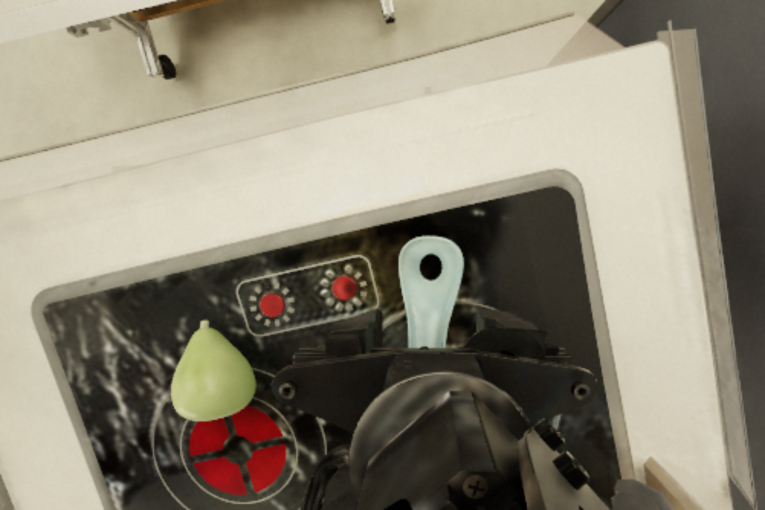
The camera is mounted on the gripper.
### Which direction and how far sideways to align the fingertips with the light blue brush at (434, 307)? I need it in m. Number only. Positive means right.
0.003

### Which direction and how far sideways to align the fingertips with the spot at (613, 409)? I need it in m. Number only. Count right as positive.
0.094

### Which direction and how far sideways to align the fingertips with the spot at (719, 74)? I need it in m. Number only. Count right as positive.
0.246

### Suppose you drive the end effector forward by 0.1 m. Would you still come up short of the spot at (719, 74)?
yes

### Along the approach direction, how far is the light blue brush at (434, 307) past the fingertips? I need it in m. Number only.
0.009

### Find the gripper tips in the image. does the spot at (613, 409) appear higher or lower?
lower

